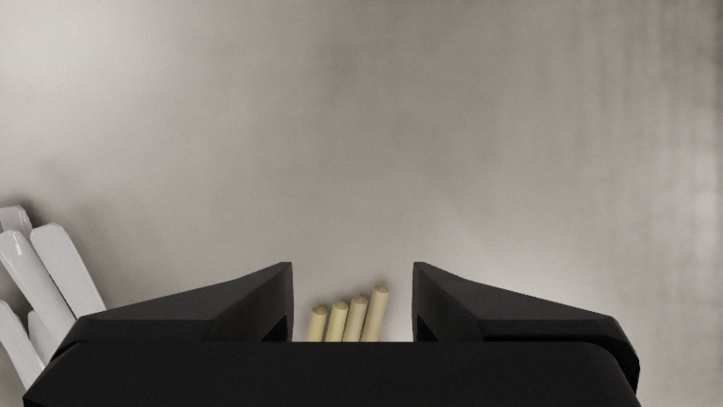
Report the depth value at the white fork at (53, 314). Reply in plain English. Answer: The depth of the white fork at (53, 314) is 0.239m.
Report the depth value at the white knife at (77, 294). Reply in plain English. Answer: The depth of the white knife at (77, 294) is 0.231m.
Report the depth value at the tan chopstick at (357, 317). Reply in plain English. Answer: The depth of the tan chopstick at (357, 317) is 0.250m.
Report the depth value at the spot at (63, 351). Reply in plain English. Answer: The depth of the spot at (63, 351) is 0.091m.
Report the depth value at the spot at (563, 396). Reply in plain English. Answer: The depth of the spot at (563, 396) is 0.081m.
